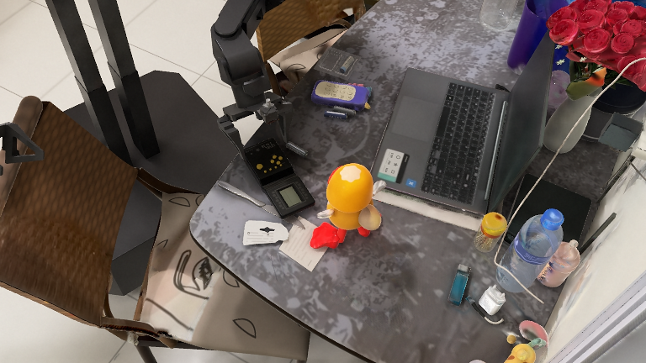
1. So how far is the yellow duck toy @ x=344, y=212 from the purple toy phone @ x=320, y=95?
~39.5cm
2. Determine the distance from the grey laptop @ x=447, y=138 to the black battery-powered gadget @ x=280, y=169.
~36.4cm
3. How far away does the black battery-powered gadget @ x=280, y=169 sit from the point where this was shot?
~116.3cm
4. How far is the clear plastic tray @ x=334, y=60 from where the picture was taken?
~138.7cm
5. Tell me if the purple toy phone @ x=320, y=95 is nearer to the camera than 200cm.
Yes
